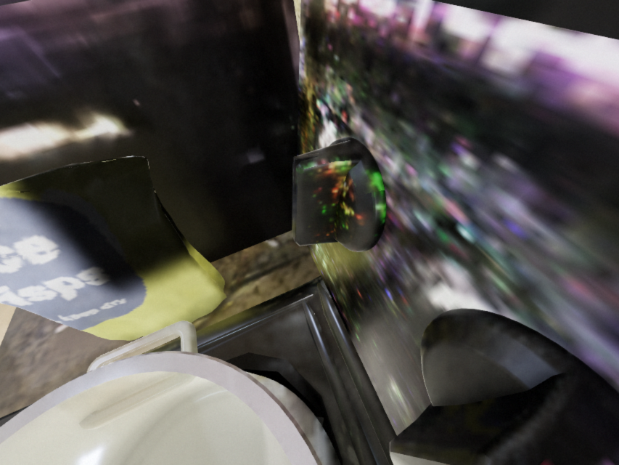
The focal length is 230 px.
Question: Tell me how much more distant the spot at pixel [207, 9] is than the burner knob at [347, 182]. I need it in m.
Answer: 0.117 m

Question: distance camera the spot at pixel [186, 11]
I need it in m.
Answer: 0.187 m

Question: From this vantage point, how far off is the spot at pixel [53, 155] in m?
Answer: 0.227 m

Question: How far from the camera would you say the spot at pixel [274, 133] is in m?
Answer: 0.285 m

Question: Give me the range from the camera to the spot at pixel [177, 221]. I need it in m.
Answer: 0.328 m

